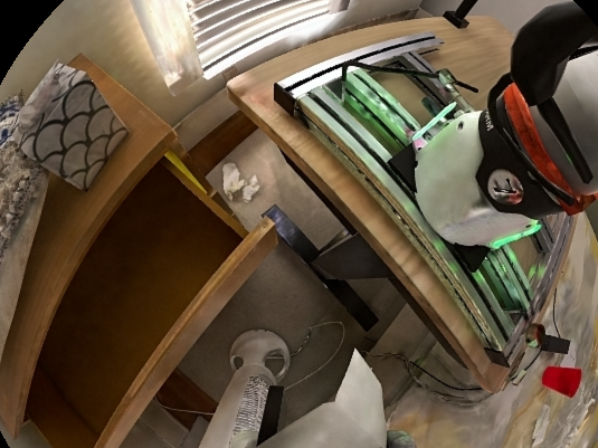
To be level with the scale patterned tissue box near (66, 139), the gripper must still advance 0.114m.
The horizontal offset in the image from the tool tip to the scale patterned tissue box near (66, 139) is 0.291m left.
From the hand camera's perspective, the scale patterned tissue box near (66, 139) is offset from the gripper centerline by 0.177m up.
